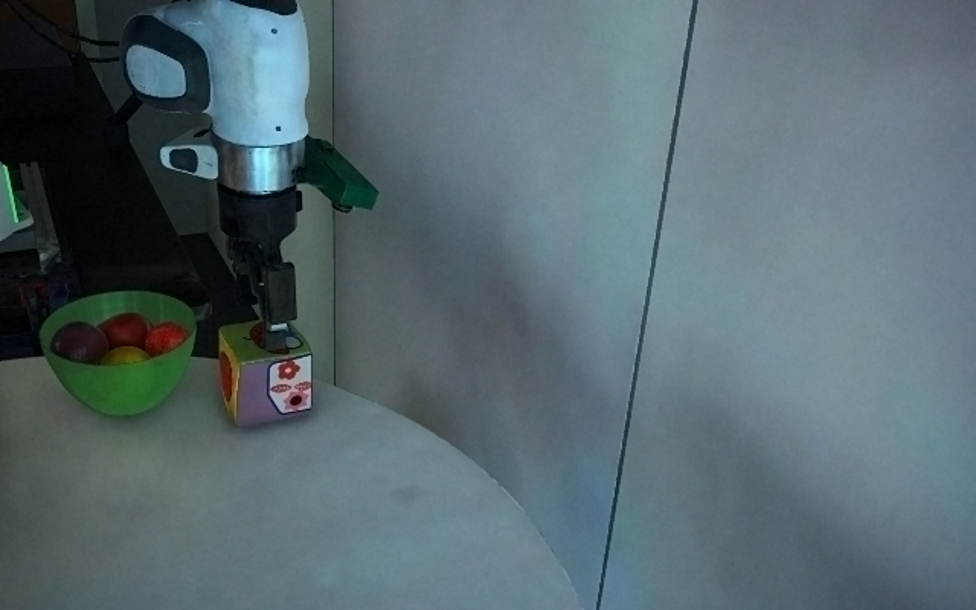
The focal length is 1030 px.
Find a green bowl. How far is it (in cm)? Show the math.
Position in the image: (102, 388)
Edge pixels: (44, 353), (190, 353)
Size in pixels = 190 - 44 = 146 px
Physical size ≈ 13.8 cm
Depth = focal length × physical size / size in pixels = 1030 × 13.8 / 146 = 97.4 cm
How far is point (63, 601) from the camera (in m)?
0.845
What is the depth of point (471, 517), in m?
0.972
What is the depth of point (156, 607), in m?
0.846
